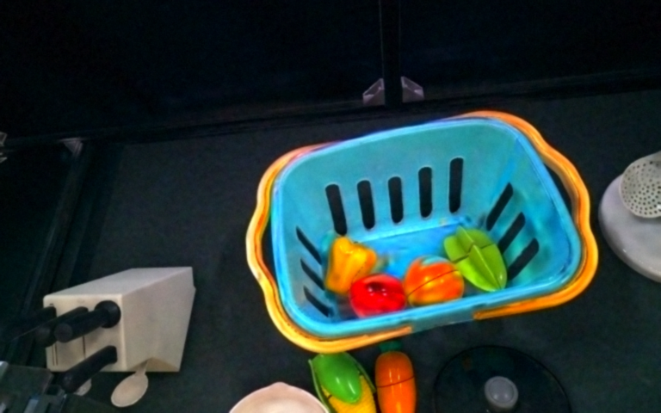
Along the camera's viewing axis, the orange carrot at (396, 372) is 41.4 cm out.
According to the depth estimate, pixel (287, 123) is 63.0 cm from the camera.
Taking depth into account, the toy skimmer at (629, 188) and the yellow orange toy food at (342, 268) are 30.2 cm apart.
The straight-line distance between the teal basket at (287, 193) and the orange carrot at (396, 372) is 19.0 cm.
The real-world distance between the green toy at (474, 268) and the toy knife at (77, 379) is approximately 35.3 cm.
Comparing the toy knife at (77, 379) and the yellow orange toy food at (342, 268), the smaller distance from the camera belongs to the toy knife.
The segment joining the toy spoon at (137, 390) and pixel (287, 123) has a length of 37.3 cm.
